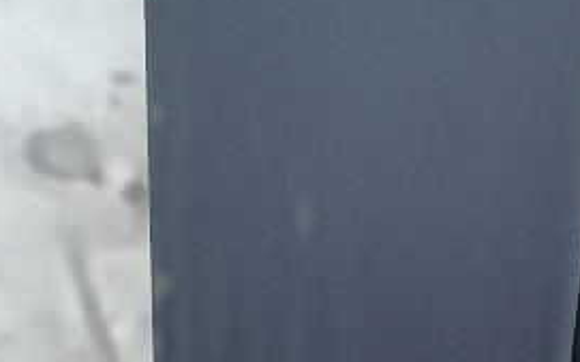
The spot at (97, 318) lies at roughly 24.3 centimeters from the camera.
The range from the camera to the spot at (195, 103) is 17.5 centimeters.
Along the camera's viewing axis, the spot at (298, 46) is 17.1 centimeters out.
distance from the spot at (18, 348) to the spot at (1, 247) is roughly 1.7 centimeters
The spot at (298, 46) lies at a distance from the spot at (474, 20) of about 1.8 centimeters.
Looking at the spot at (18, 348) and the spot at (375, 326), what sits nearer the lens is the spot at (375, 326).
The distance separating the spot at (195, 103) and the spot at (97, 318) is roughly 7.6 centimeters.
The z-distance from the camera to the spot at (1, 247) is 23.8 centimeters.
